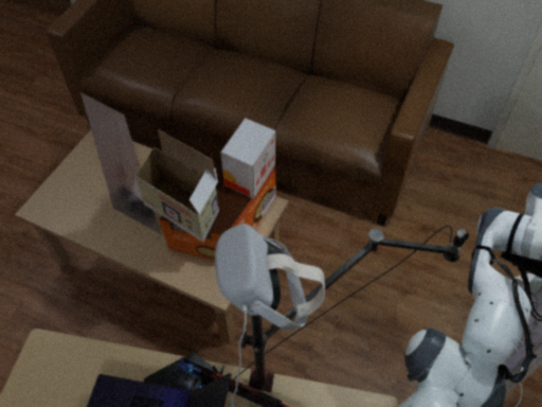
(1) Work out how far the white carton @ <241, 165> is from the camera's viewpoint.
Solution: That's 212 centimeters.
(2) From this vantage point, how far off is the headset @ <239, 270>?
Solution: 112 centimeters from the camera.
(3) Tell me which of the spot at <426, 377> and the open carton @ <196, 201> is more distant from the lens.
Solution: The open carton @ <196, 201> sits farther back.
(4) Compute the depth of the spot at <173, 141> in camera coordinates.
Solution: 205 centimeters, roughly.
